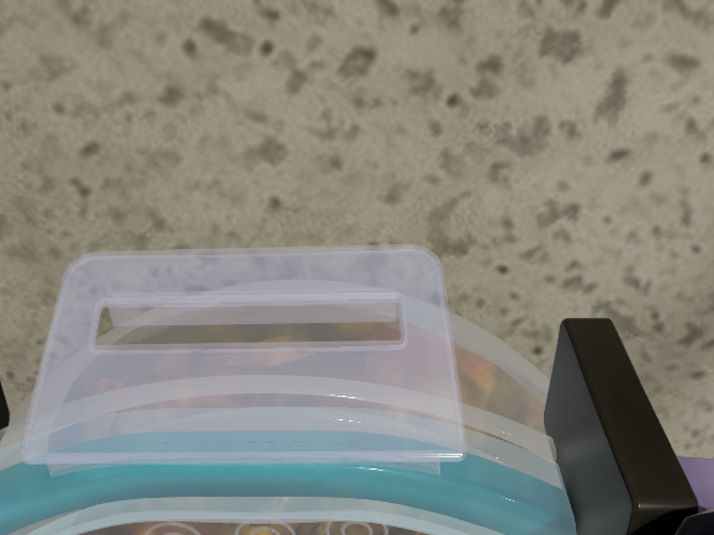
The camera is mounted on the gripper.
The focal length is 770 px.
Tell me how far into the scene the surface at (269, 152) sits, measured from the camera.
A: 6.0 centimeters
B: 16.9 centimeters
C: 10.1 centimeters
B
what is distance of the surface at (332, 105) to the camera
A: 5.2 centimeters
B: 9.2 centimeters
C: 16.3 centimeters
C
How far apart are the surface at (683, 499) and the surface at (324, 195) in real space, point to point?
A: 21.0 centimeters
B: 10.7 centimeters
B
